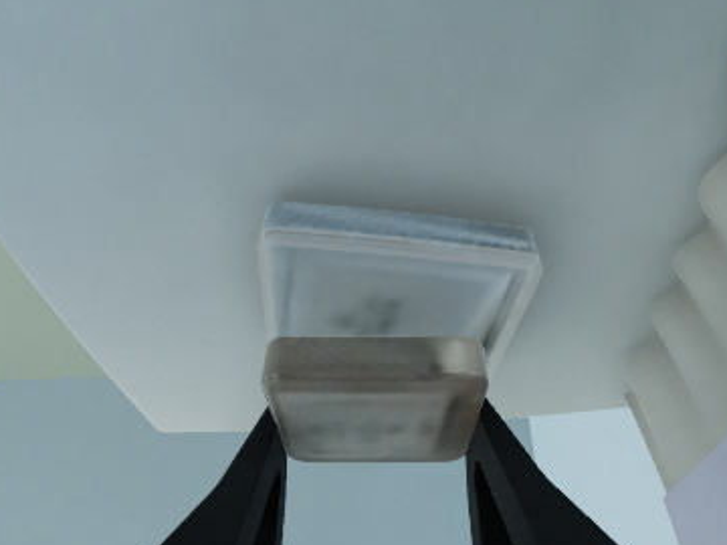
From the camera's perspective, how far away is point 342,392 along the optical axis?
4.10 inches

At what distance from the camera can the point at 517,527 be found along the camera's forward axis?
84mm

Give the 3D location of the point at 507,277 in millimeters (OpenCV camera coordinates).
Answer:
(40, 1, 150)

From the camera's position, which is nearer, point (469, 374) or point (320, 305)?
point (469, 374)

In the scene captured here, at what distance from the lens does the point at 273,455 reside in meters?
0.110

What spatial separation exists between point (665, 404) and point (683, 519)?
0.047m

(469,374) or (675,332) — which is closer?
(469,374)

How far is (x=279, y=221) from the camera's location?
13.9 cm

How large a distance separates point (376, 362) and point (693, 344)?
4.67 inches

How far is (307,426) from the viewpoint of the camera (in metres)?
0.116

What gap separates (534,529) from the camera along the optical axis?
0.078m

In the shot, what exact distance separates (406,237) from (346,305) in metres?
0.032

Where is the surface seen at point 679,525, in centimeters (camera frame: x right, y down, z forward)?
(12.4, 9.6, 17.4)

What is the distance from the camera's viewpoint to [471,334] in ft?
0.559

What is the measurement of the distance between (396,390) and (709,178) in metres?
0.104

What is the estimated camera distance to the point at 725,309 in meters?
0.135
